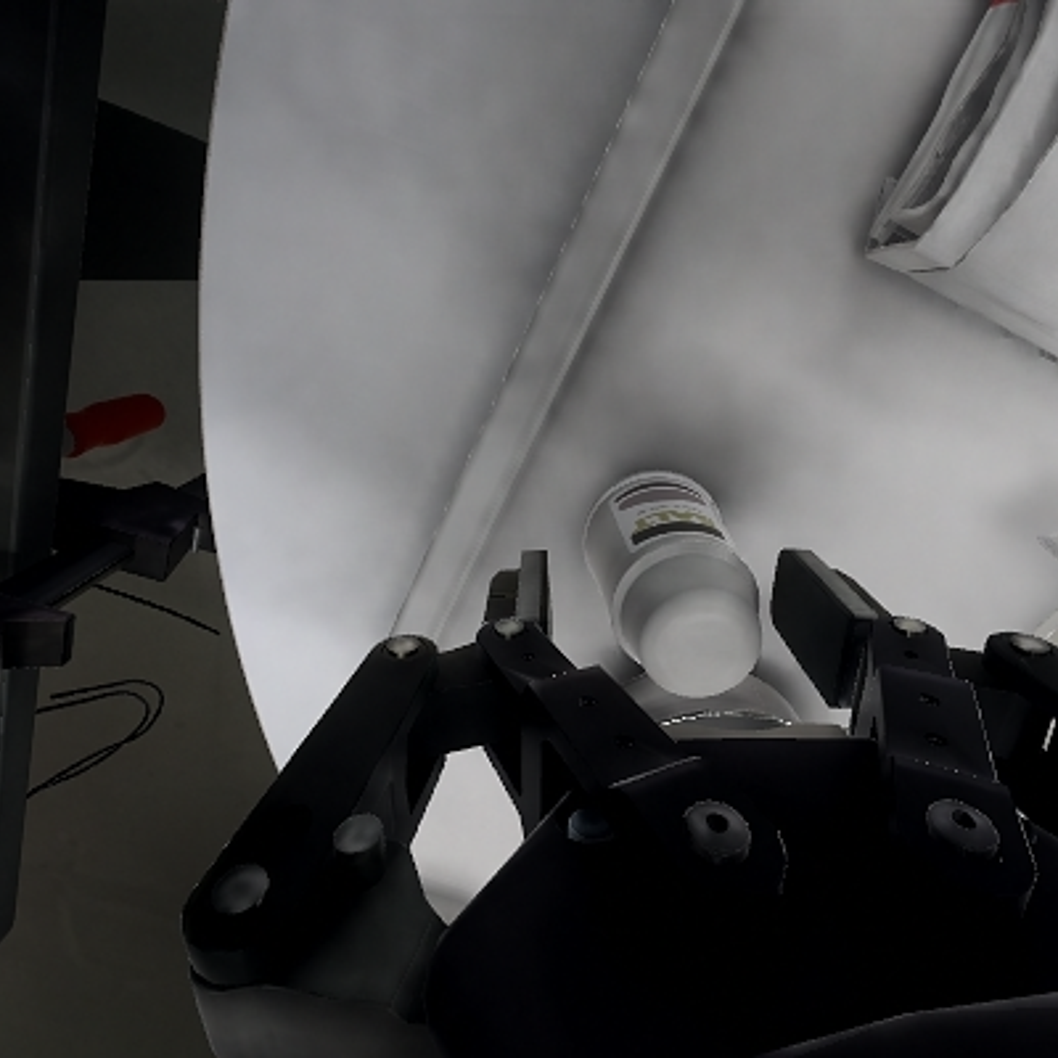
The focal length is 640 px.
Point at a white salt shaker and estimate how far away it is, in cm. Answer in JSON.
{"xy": [678, 585], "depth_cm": 14.5}
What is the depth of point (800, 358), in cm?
19.0
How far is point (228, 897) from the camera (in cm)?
6.5
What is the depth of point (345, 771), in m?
0.084
